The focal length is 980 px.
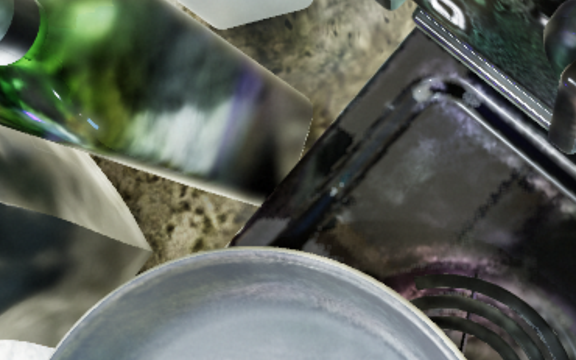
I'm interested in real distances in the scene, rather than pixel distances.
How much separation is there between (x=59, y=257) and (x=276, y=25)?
20.1 centimetres

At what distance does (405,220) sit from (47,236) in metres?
0.194

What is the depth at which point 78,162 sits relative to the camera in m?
0.576

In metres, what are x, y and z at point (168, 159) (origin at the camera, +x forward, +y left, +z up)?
(0.451, 0.055, 0.009)

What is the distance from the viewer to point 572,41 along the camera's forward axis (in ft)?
0.896

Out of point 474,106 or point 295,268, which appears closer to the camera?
point 295,268

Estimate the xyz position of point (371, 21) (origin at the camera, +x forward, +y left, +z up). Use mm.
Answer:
(602, -51, 98)

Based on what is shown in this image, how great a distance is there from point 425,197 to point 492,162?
4.0 centimetres

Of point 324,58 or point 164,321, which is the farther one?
point 324,58

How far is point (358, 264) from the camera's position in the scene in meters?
0.531

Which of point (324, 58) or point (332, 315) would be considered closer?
point (332, 315)

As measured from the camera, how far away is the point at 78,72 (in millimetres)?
388

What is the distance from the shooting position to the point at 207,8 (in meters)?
0.594

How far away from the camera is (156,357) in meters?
0.541

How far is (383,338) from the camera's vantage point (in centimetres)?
49.6

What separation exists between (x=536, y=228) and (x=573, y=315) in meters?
0.048

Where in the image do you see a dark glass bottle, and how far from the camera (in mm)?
[81,95], 391 mm

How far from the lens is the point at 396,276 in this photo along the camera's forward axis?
0.523 meters
